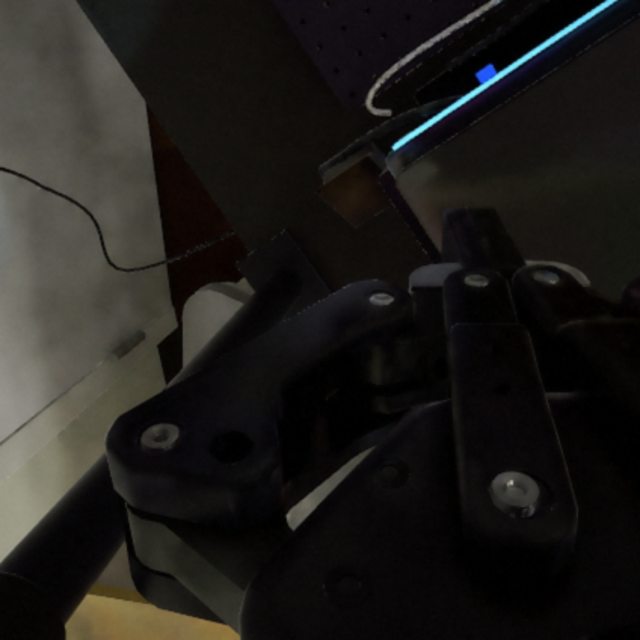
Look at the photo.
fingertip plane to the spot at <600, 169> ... 25 cm.
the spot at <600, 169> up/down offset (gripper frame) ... Down 6 cm.
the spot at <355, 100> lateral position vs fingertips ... Left 2 cm.
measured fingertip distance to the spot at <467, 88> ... 38 cm.
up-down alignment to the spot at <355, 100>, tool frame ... Down 6 cm.
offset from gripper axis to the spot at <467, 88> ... Right 7 cm, down 3 cm.
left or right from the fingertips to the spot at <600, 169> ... Right.
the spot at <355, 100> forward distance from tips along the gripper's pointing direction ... 44 cm.
